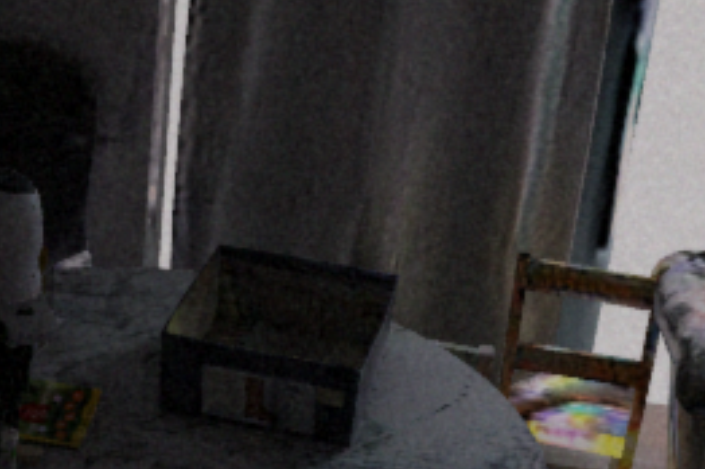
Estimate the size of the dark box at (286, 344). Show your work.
Real span: about 29.9 cm
Opposite edges: (166, 322), (381, 362)
Span in the image = sqrt((381 - 166)^2 + (362 - 322)^2) = 219 px
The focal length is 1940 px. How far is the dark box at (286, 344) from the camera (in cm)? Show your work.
Distance = focal length * real span / span in the image = 1940 * 29.9 / 219 = 264.9 cm
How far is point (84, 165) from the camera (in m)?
3.79
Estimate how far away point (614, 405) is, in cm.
371.6
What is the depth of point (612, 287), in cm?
349.2
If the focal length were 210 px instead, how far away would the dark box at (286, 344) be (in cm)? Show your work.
Distance = focal length * real span / span in the image = 210 * 29.9 / 219 = 28.7 cm
